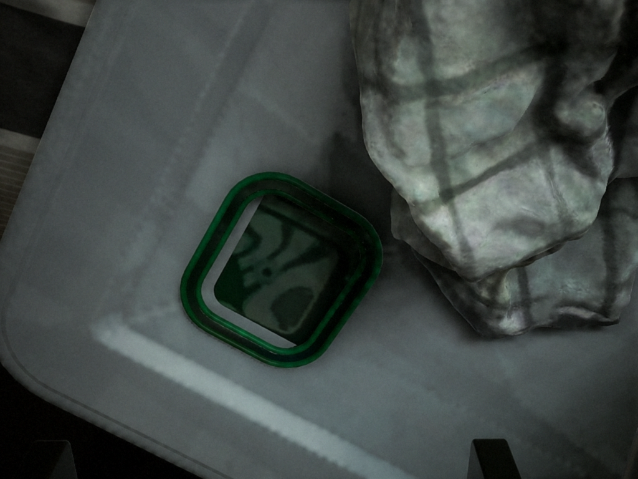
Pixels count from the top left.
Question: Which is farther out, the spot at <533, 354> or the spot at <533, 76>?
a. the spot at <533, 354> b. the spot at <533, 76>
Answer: a

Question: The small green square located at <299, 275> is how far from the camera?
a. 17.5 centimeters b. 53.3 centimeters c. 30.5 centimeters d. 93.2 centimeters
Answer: c

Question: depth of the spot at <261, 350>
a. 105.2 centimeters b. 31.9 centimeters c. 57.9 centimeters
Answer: b

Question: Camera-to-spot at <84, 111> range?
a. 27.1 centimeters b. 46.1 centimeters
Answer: a

